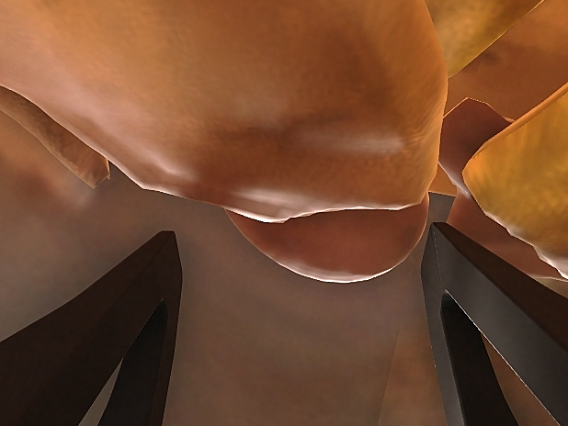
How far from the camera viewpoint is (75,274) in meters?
0.104

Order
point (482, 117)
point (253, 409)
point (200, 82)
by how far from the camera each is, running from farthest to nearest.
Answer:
point (253, 409) > point (482, 117) > point (200, 82)

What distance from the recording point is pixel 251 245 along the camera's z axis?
0.124m

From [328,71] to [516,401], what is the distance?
0.091 m

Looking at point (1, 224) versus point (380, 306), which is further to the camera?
point (380, 306)

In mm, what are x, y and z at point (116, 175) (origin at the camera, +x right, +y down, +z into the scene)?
(-37, -8, 110)

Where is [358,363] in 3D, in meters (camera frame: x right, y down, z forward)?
(0.018, 0.036, 0.117)

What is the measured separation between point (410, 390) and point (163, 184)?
7.4cm

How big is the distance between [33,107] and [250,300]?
2.48 inches

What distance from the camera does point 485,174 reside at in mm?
74

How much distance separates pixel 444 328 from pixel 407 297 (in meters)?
0.030

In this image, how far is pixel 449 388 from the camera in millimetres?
90

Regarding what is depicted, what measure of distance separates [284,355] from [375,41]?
87mm

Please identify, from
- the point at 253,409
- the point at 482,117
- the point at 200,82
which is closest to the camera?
the point at 200,82

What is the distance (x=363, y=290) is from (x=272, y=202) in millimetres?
53

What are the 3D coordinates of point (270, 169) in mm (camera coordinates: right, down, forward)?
(-2, -6, 71)

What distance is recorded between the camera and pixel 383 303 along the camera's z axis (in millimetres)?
123

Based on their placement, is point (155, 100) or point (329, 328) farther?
point (329, 328)

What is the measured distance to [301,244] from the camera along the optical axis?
0.098 metres

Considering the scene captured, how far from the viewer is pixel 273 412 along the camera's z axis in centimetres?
11.3

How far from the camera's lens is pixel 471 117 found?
82mm

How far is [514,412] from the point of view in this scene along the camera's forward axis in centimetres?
10.5

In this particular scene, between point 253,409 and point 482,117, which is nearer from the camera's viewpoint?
point 482,117
